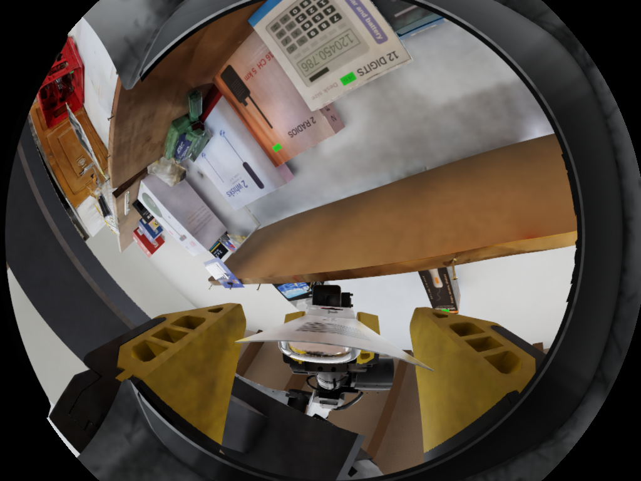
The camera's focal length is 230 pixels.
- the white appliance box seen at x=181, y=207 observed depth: 660 mm.
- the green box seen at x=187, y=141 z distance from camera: 447 mm.
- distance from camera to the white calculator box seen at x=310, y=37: 216 mm.
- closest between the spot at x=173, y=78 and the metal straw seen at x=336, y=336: The metal straw seen at x=336, y=336.
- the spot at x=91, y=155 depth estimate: 322 mm.
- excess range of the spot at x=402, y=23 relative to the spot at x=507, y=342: 122 mm.
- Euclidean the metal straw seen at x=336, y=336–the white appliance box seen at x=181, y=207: 773 mm.
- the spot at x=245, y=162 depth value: 497 mm.
